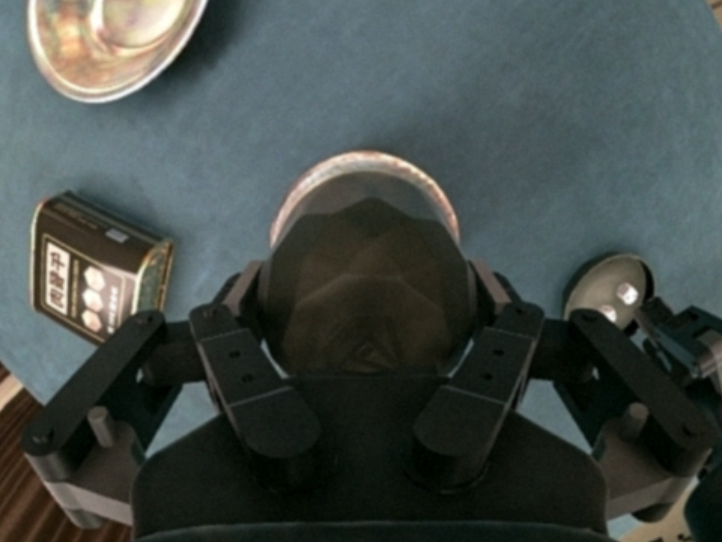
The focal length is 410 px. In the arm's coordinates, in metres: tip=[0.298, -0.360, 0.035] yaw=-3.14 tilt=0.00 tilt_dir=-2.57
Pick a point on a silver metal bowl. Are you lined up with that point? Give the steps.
Silver metal bowl: pixel (98, 36)
Going straight down, the gripper lands at: (366, 249)
Error right in the picture: about -0.179 m
Error up in the picture: about 0.120 m
Picture right, in the arm's axes = (cos(yaw), sin(yaw)) = (cos(-3.14), sin(-3.14)) = (-1.000, -0.002)
Picture up, in the arm's axes = (-sin(yaw), cos(yaw)) = (0.002, -1.000)
Move = error right * picture right + error up * picture up = -0.179 * (-1.000, -0.002) + 0.120 * (0.002, -1.000) = (0.179, -0.120) m
New position = tip + move = (0.298, -0.360) + (0.179, -0.120) = (0.477, -0.480) m
Length of the move = sqrt(0.179^2 + (-0.120)^2) = 0.216 m
Lined up (within 0.02 m)? 0.216 >= 0.02, so no
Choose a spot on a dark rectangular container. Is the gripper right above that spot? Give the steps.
Dark rectangular container: pixel (127, 258)
Going straight down, the gripper lands at: (366, 249)
Error right in the picture: about -0.141 m
Error up in the picture: about -0.016 m
Picture right, in the arm's axes = (cos(yaw), sin(yaw)) = (cos(-3.14), sin(-3.14)) = (-1.000, -0.002)
Picture up, in the arm's axes = (-sin(yaw), cos(yaw)) = (0.002, -1.000)
Move = error right * picture right + error up * picture up = -0.141 * (-1.000, -0.002) + (-0.016) * (0.002, -1.000) = (0.141, 0.016) m
New position = tip + move = (0.298, -0.360) + (0.141, 0.016) = (0.439, -0.344) m
Length of the move = sqrt(0.141^2 + 0.016^2) = 0.142 m
Lined up (within 0.02 m)? 0.142 >= 0.02, so no
